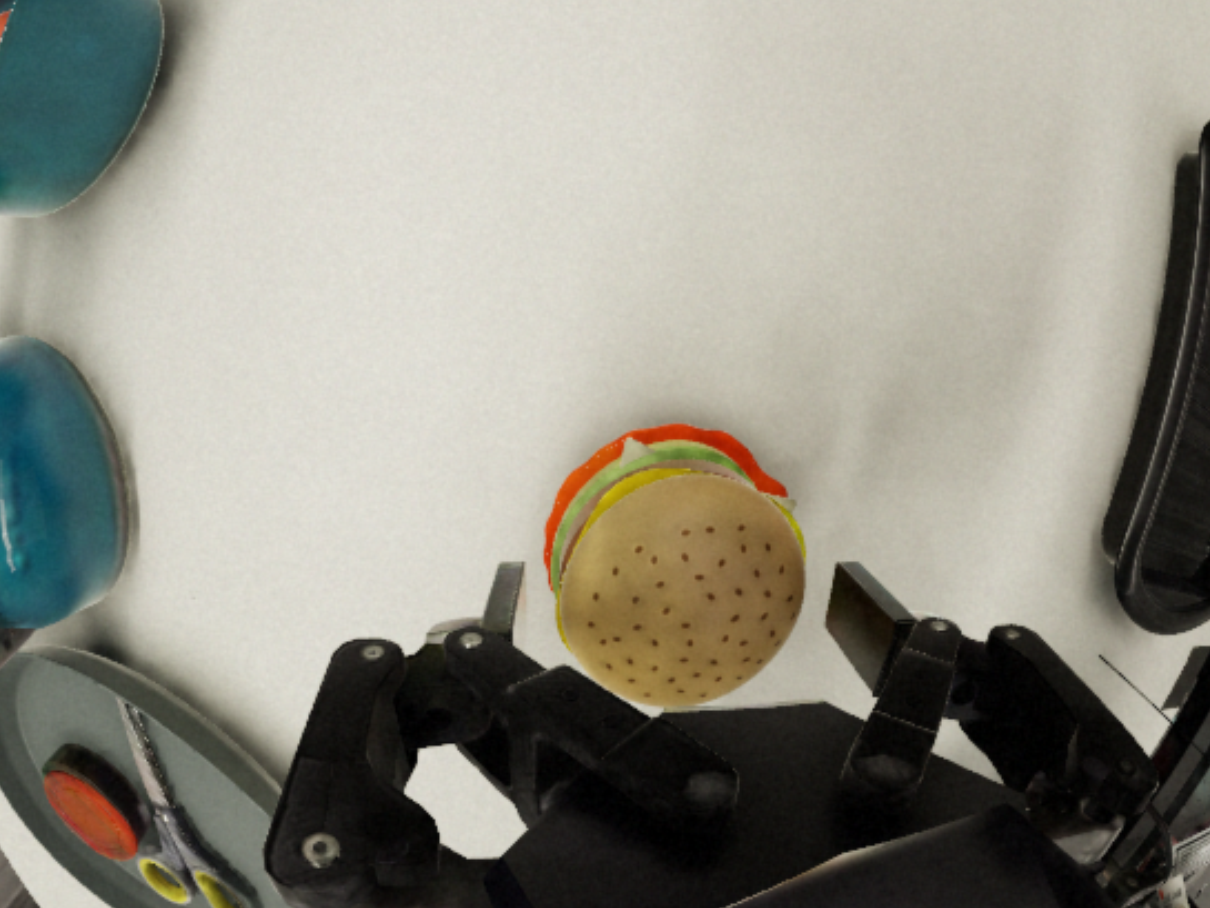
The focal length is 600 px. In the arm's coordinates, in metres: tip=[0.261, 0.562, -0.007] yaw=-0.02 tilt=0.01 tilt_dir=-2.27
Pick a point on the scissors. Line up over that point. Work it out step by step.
Scissors: at (167, 818)
Going straight down, the gripper lands at: (673, 570)
Error right in the image: about -0.247 m
Error up in the image: about -0.168 m
Image right, in the arm's axes = (cos(yaw), sin(yaw)) = (cos(-0.02), sin(-0.02)) = (1.000, -0.020)
Image up, in the arm's axes = (-sin(yaw), cos(yaw)) = (0.020, 1.000)
Move = error right * image right + error up * image up = -0.247 * (1.000, -0.020) + (-0.168) * (0.020, 1.000) = (-0.250, -0.163) m
Target = tip + move = (0.261, 0.562) + (-0.250, -0.163) = (0.011, 0.399) m
Length of the move = sqrt((-0.250)^2 + (-0.163)^2) = 0.298 m
Already lined up (within 0.02 m)? 0.298 >= 0.02, so no
